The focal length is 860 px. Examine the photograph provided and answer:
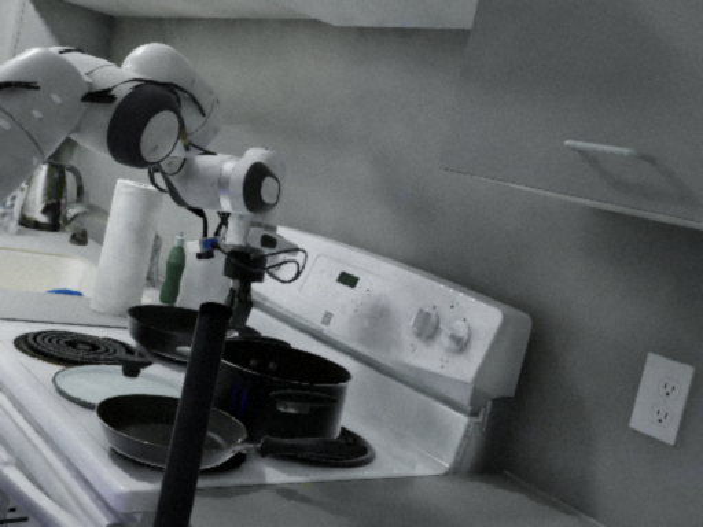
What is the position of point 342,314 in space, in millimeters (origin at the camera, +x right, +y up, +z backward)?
(-17, -95, -1599)

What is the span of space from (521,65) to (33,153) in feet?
1.95

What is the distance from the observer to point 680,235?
4.068 ft

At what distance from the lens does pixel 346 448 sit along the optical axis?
110.8 centimetres

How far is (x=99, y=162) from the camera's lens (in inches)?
114.34

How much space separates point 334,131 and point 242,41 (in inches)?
20.52

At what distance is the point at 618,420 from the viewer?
1282 mm

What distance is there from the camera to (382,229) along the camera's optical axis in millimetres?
1745

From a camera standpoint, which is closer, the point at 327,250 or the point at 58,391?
the point at 58,391

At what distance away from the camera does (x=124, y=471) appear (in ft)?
3.50

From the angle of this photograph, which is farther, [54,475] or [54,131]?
[54,475]

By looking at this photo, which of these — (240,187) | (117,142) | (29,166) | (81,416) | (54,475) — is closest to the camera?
(29,166)

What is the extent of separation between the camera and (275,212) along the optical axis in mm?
1531

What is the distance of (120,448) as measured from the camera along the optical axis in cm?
108.8

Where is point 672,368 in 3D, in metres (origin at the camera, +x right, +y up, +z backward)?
(0.453, -0.148, -1.219)

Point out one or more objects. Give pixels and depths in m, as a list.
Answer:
- stove knob (427, 321): 1.435 m
- green dish soap bottle (177, 251): 2.116 m
- paper towel roll (124, 266): 1.864 m

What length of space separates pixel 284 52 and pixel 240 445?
1.22 metres

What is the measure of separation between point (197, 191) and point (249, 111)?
2.628ft
